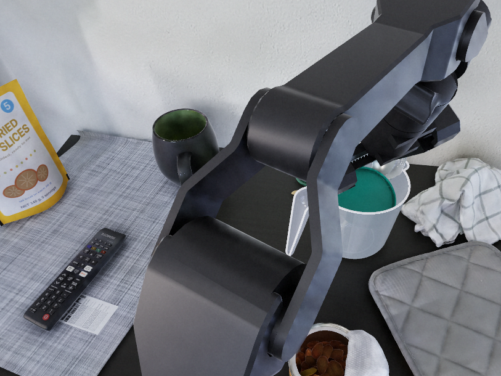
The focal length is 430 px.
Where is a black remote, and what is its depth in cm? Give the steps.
Position in the image: (98, 255)
Edges: (34, 324), (114, 230)
Size in the image = √((114 − 34)² + (324 − 230)²) = 123 px
Physical size ≈ 16.4 cm
Distance from the camera = focal length × physical size ÷ size in the image = 430 × 16.4 ÷ 123 = 57.3 cm
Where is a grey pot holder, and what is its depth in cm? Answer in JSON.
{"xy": [426, 306], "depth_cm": 56.5}
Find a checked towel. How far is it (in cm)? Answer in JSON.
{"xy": [477, 200], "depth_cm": 66.1}
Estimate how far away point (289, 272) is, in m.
0.195
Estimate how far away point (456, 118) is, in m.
0.490
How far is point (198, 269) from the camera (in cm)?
19.8
